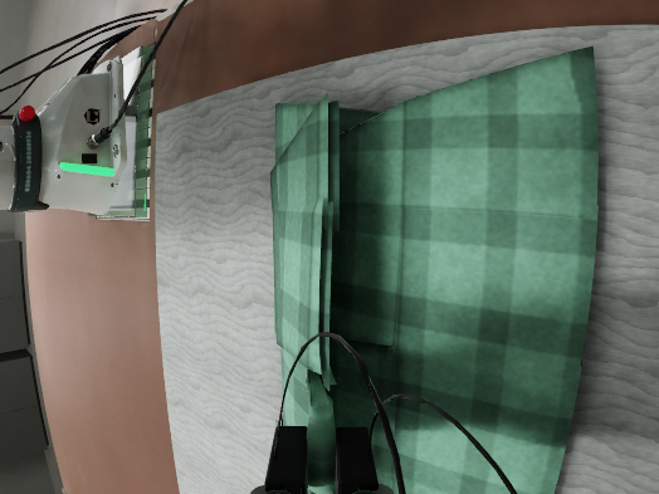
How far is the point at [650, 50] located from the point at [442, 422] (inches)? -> 7.3 inches.
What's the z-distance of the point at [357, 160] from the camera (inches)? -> 8.4 inches.
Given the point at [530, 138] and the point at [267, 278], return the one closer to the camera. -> The point at [530, 138].
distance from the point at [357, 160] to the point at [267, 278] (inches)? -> 4.0 inches.
